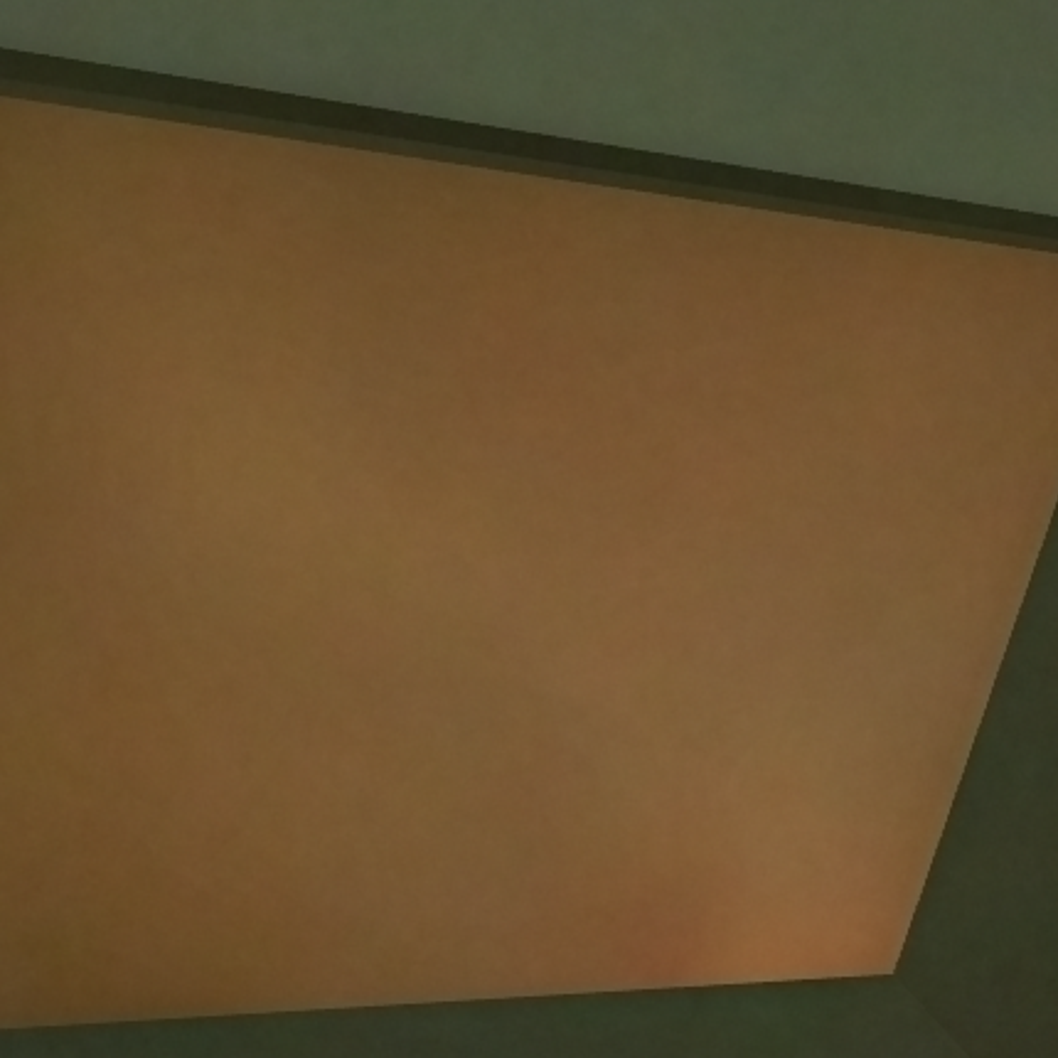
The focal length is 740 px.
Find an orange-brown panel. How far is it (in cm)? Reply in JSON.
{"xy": [370, 549], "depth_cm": 21.9}
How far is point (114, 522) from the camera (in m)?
0.205
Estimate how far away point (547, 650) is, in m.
0.239
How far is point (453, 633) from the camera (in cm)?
23.2
